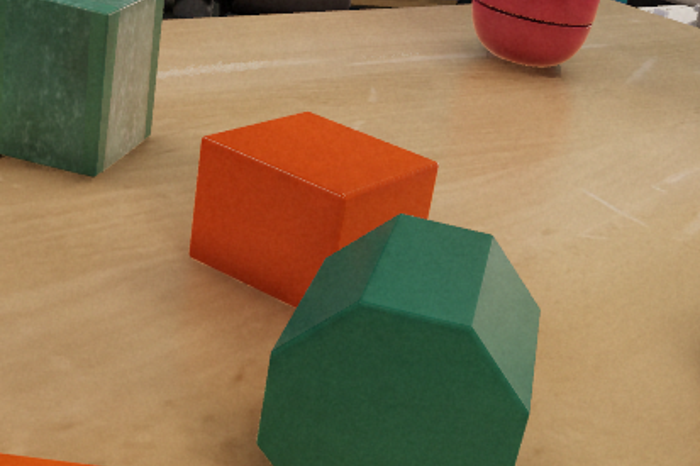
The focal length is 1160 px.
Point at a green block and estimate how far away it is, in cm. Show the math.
Pixel: (378, 444)
Edges: (274, 346), (530, 410)
Apparent span = √((530 − 274)² + (410 − 346)²) = 264 px
Physical span ≈ 3.6 cm
Depth = focal length × physical span / apparent span = 1160 × 3.6 / 264 = 15.8 cm
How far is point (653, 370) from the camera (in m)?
0.242
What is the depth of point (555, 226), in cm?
30.8
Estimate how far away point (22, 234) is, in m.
0.239
